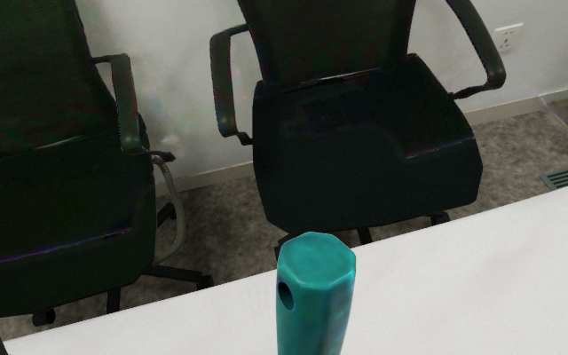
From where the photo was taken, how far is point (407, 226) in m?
1.337

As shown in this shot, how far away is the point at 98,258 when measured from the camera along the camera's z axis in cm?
88.4

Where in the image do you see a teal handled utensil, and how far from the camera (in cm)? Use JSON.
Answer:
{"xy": [319, 264], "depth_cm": 11.3}

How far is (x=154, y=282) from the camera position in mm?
1334

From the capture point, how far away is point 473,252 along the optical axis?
0.503 meters

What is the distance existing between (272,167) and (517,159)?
0.999 m

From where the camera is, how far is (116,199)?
38.90 inches

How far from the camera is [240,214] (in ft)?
4.810

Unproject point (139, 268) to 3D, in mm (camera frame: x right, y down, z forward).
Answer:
(-314, 198, 863)

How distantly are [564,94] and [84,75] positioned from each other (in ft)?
5.505

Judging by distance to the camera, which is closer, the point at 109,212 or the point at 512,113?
the point at 109,212

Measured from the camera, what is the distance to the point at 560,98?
155.4 centimetres

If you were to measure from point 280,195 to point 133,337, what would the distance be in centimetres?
49.5

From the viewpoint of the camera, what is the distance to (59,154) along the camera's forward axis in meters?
1.125

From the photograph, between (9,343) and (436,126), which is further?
(436,126)

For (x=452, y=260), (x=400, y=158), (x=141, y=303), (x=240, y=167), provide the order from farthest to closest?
(x=240, y=167) → (x=141, y=303) → (x=400, y=158) → (x=452, y=260)

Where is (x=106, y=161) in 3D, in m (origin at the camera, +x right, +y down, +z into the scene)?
(-0.482, -0.042, 1.078)

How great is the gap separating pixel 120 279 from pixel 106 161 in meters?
0.373
